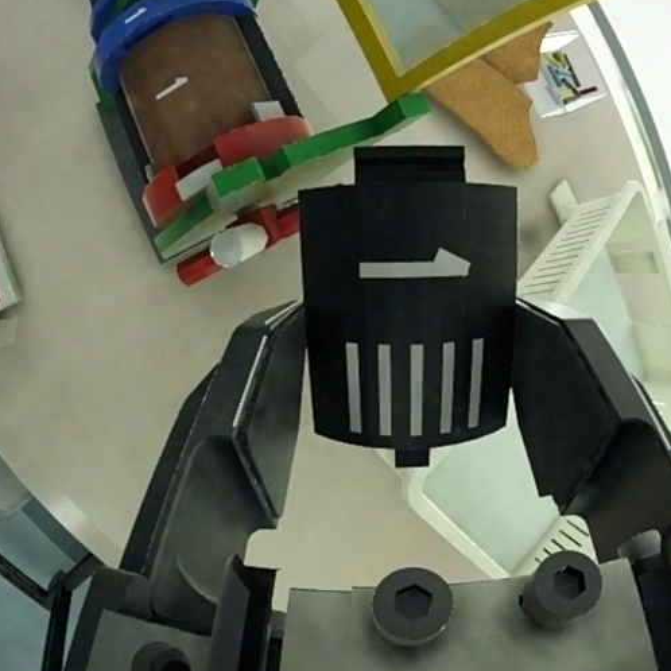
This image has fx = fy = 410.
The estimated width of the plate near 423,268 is 49 millimetres.
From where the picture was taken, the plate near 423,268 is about 82 millimetres away.
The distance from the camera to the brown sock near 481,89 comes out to 318 millimetres.
